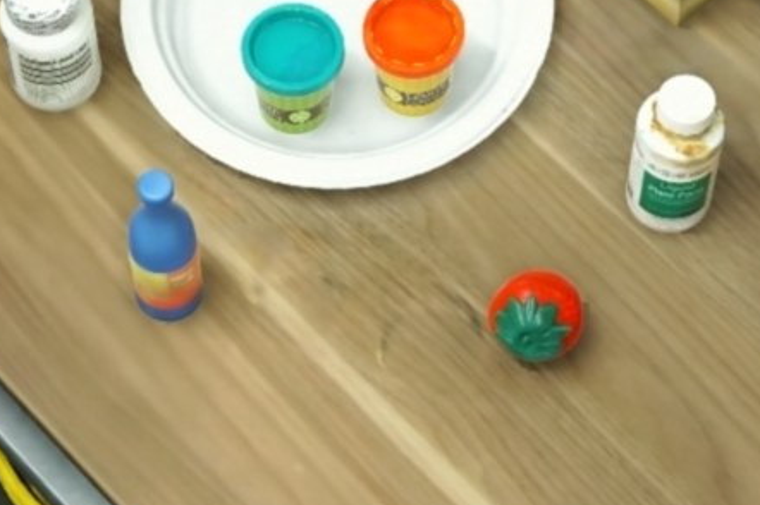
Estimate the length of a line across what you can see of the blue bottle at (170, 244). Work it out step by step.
Physical span ~ 3.2 cm
Opposite edges: (129, 250), (197, 241)
Span in pixels = sqrt((197 - 129)**2 + (250 - 241)**2) = 69 px
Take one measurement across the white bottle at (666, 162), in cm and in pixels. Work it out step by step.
Physical span ~ 4.1 cm
Opposite edges: (631, 156), (716, 171)
Span in pixels = sqrt((716 - 631)**2 + (171 - 156)**2) = 86 px
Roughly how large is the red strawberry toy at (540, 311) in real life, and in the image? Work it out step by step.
Physical span ~ 4.4 cm
Opposite edges: (505, 347), (570, 282)
Span in pixels = sqrt((570 - 505)**2 + (347 - 282)**2) = 92 px
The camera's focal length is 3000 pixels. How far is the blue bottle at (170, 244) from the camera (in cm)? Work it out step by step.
Distance = focal length * physical span / span in pixels = 3000 * 3.2 / 69 = 139.1 cm
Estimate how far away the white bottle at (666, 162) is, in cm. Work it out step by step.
Distance = focal length * physical span / span in pixels = 3000 * 4.1 / 86 = 143.0 cm
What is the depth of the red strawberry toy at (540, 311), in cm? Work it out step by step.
Distance = focal length * physical span / span in pixels = 3000 * 4.4 / 92 = 143.5 cm
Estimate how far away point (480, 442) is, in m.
1.42
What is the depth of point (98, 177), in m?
1.50
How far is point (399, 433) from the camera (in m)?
1.42
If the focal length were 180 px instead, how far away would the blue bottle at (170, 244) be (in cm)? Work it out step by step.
Distance = focal length * physical span / span in pixels = 180 * 3.2 / 69 = 8.3 cm
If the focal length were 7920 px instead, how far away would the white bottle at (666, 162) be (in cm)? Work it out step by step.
Distance = focal length * physical span / span in pixels = 7920 * 4.1 / 86 = 377.6 cm
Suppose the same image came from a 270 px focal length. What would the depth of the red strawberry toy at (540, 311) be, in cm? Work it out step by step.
Distance = focal length * physical span / span in pixels = 270 * 4.4 / 92 = 12.9 cm
